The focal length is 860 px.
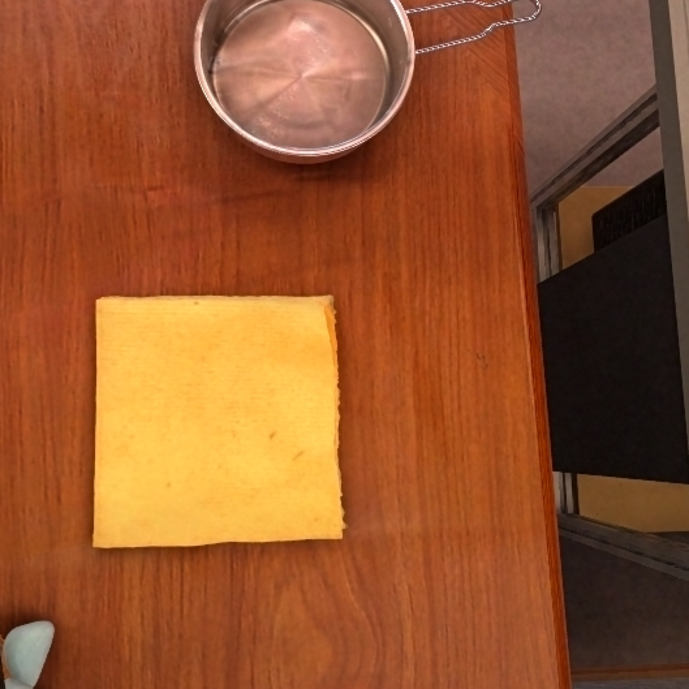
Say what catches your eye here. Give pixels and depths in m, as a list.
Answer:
- yellow folded cloth (209, 455): 0.369 m
- silver metal vessel (270, 52): 0.397 m

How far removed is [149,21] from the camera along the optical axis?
0.393 metres

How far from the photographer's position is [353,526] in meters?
0.378

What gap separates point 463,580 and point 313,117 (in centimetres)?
21.9

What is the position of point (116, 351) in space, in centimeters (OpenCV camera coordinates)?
(-9.9, 0.3, 36.9)

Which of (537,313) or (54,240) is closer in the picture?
(54,240)

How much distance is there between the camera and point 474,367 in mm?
391

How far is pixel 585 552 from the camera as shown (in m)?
1.028

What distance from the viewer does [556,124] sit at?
1086 mm

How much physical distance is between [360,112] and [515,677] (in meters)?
0.260

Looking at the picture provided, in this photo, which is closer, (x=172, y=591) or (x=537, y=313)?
(x=172, y=591)

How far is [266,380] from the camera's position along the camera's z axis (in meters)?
0.375

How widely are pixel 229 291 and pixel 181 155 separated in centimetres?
6.7

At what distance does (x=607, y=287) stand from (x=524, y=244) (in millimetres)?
148

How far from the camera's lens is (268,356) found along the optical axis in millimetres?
376

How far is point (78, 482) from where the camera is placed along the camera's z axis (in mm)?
367

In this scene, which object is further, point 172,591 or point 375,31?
point 375,31

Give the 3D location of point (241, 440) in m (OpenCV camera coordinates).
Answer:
(-0.044, 0.041, 0.371)
